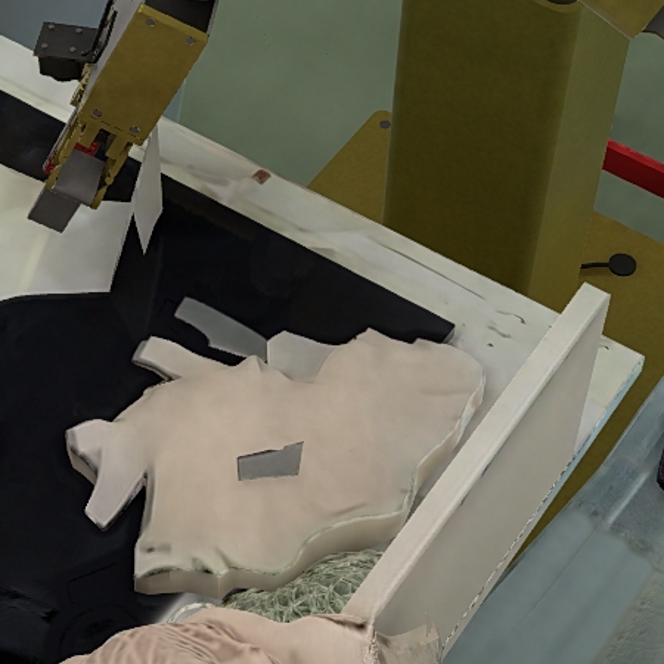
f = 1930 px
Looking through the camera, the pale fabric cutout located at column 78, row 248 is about 122.0cm away.
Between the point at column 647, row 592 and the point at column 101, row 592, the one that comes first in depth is the point at column 101, row 592.
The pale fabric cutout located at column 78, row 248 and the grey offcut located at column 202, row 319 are 9.7cm apart.
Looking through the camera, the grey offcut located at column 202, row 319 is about 118.8cm away.
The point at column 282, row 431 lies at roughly 111.8cm from the camera.
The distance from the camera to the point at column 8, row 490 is 110.6cm.
